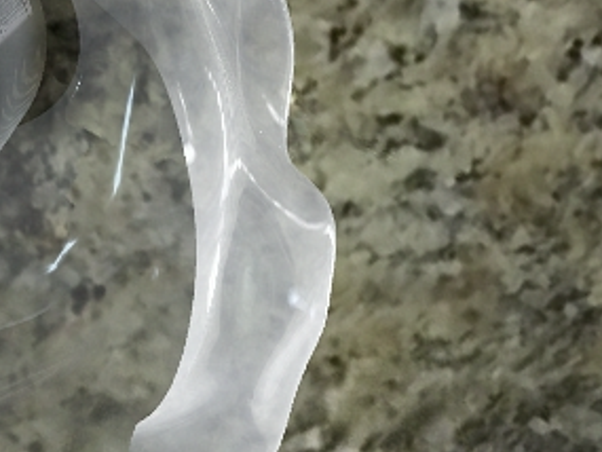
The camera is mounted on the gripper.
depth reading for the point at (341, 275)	15.8 inches
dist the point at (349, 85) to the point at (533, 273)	2.8 inches
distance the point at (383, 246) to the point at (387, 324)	0.9 inches
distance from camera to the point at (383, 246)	15.7 inches
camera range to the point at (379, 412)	16.2 inches
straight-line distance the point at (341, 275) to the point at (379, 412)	1.6 inches
